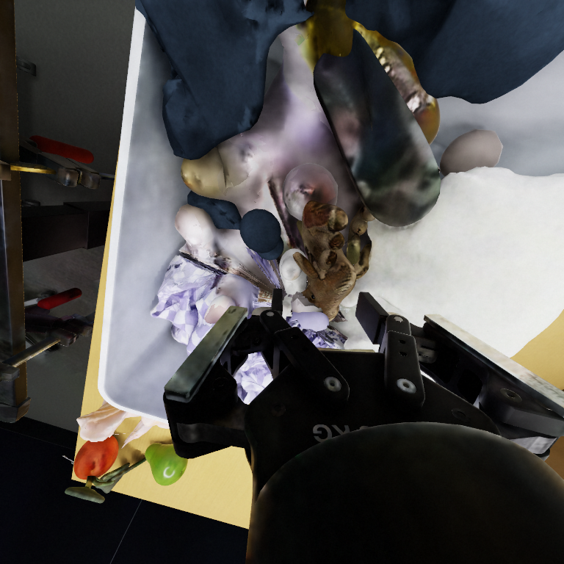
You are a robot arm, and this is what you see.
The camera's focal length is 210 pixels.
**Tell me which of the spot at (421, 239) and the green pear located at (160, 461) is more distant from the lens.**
the green pear located at (160, 461)

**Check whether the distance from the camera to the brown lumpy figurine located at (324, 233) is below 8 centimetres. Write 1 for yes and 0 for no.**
0

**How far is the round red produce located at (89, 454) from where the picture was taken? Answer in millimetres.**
Maybe 425 millimetres.

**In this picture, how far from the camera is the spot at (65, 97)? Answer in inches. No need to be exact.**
Maybe 34 inches.

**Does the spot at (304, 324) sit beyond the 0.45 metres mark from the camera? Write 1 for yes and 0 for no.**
0

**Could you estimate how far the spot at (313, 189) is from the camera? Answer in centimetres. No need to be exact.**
Roughly 16 centimetres from the viewpoint.

